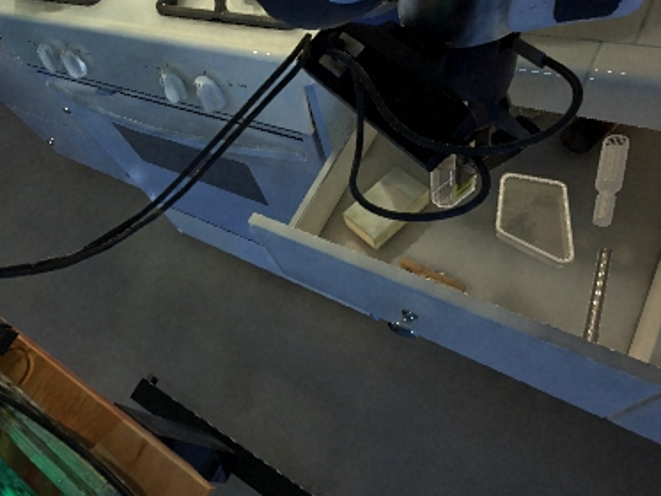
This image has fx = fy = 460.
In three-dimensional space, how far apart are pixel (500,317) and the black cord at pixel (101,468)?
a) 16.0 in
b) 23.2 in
a) 16.0 in
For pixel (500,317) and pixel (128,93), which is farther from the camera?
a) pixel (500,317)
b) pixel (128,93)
b) pixel (128,93)
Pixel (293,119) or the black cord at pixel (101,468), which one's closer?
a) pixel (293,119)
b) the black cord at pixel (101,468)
b) the black cord at pixel (101,468)
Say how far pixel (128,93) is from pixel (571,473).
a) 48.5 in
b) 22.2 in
a) 48.5 in
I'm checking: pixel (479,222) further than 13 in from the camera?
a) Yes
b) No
a) Yes
